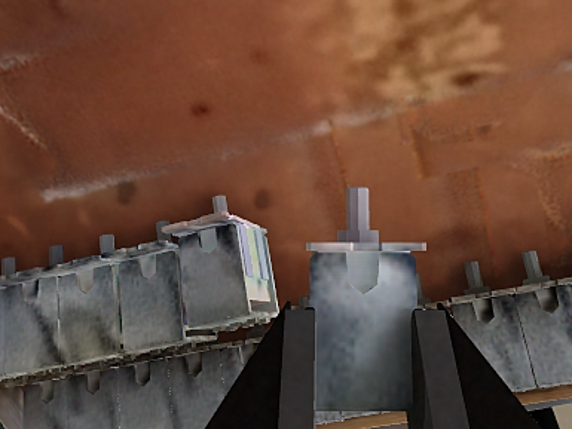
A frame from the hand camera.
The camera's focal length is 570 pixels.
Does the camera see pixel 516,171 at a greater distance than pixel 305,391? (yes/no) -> yes
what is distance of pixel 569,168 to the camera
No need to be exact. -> 20cm
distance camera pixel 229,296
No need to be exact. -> 20cm
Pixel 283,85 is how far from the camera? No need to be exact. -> 20cm
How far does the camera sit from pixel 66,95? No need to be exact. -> 21cm
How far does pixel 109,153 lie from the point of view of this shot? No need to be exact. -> 22cm
